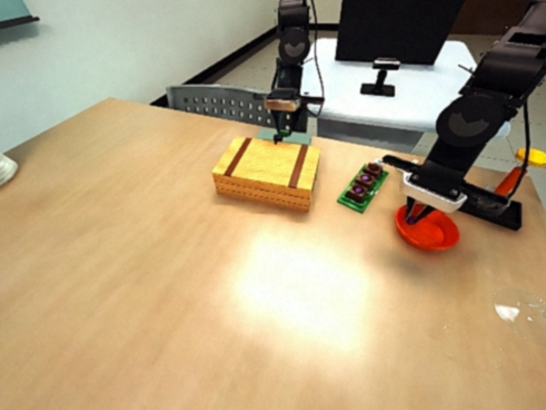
the tray at pixel (x=353, y=205) range from camera:
0.503 m
the chest at pixel (x=244, y=173) distance to camera:
0.476 m
closer to viewer the orange bowl at pixel (x=424, y=233) vs the spot at pixel (x=468, y=152):
The spot at pixel (x=468, y=152)
the stemmed glass at pixel (x=525, y=306) compared to the spot at pixel (x=490, y=262), nearer:
The stemmed glass at pixel (x=525, y=306)
the spot at pixel (x=373, y=245) camera distance:
0.450 m
viewer distance to the spot at pixel (x=331, y=286):
0.401 m
more remote of the spot at pixel (x=351, y=218) and the spot at pixel (x=287, y=284):
The spot at pixel (x=351, y=218)
